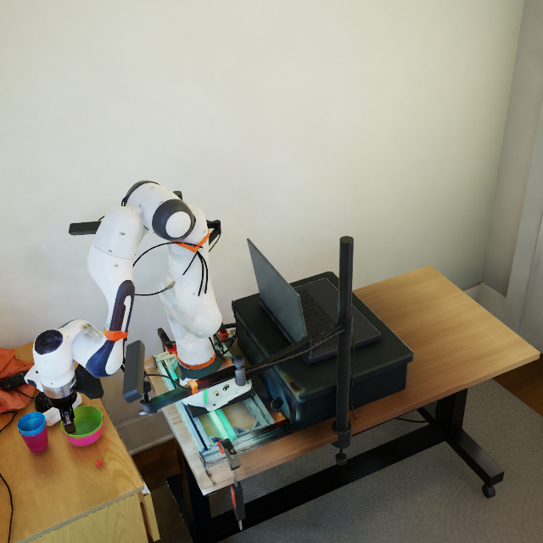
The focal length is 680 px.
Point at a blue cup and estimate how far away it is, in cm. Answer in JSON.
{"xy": [36, 423], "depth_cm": 196.0}
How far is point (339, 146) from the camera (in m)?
2.738
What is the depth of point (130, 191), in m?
1.732
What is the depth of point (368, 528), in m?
2.578
